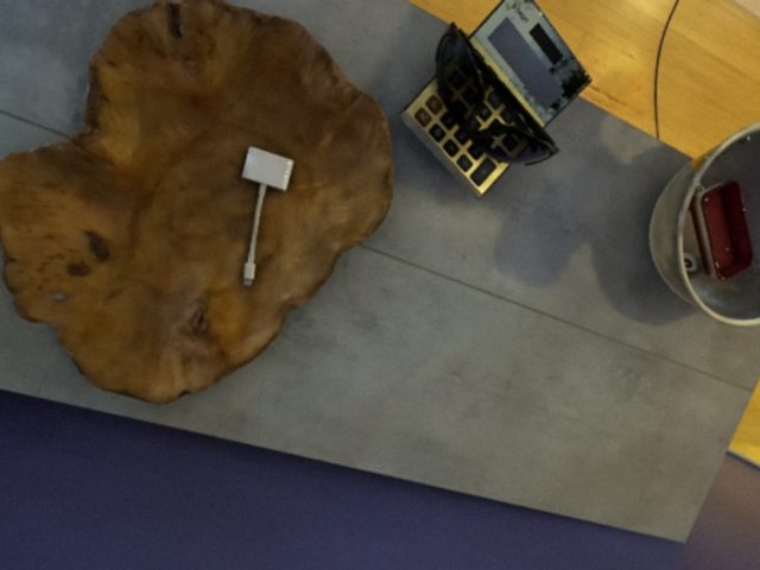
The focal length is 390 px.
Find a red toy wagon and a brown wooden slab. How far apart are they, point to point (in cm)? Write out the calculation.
Red toy wagon: at (724, 201), depth ≈ 41.9 cm
Brown wooden slab: at (151, 292), depth ≈ 32.8 cm
Difference across the image ≈ 57.4 cm
Depth difference = 41.9 - 32.8 = 9.1 cm
Total distance = sqrt(difference across the image^2 + depth difference^2) = sqrt(57.4^2 + 9.1^2) = 58.1 cm
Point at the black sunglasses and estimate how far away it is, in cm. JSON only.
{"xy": [463, 67], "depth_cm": 29.3}
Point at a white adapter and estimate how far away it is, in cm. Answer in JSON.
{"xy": [258, 168], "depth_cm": 32.8}
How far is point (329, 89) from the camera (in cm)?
30.7
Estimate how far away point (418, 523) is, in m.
0.384
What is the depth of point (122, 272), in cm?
31.6
